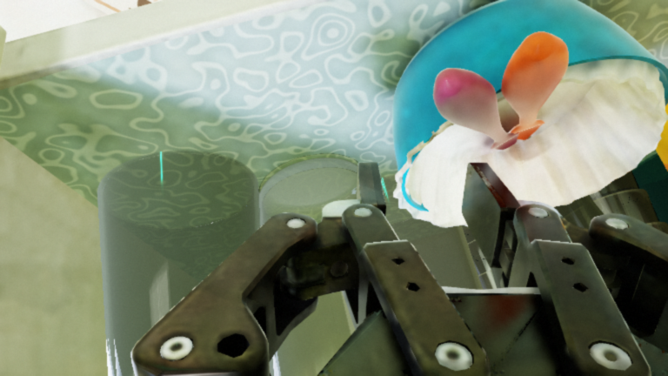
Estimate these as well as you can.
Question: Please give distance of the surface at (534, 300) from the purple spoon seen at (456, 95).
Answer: Approx. 60 millimetres.

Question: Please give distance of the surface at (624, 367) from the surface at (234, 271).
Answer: Approx. 75 millimetres.

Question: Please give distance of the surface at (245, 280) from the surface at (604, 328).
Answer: Approx. 69 millimetres.

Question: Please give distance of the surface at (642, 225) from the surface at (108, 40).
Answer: Approx. 190 millimetres.

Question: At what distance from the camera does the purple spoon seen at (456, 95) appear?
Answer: Approx. 129 millimetres.

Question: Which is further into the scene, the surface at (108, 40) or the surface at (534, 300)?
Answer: The surface at (108, 40).

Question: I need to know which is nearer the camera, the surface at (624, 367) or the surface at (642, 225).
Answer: The surface at (624, 367).

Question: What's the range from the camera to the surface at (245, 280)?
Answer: Approx. 98 millimetres.

